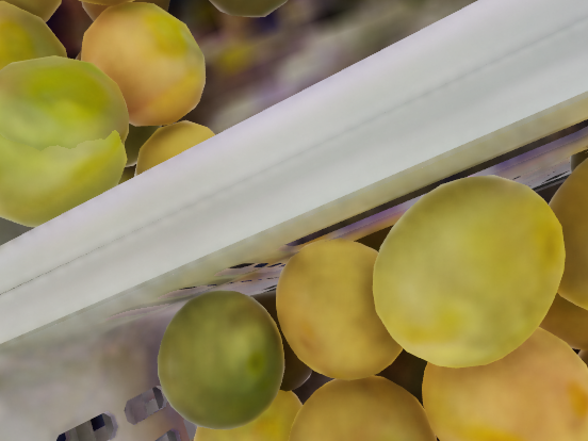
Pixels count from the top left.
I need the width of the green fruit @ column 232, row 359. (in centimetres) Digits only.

5

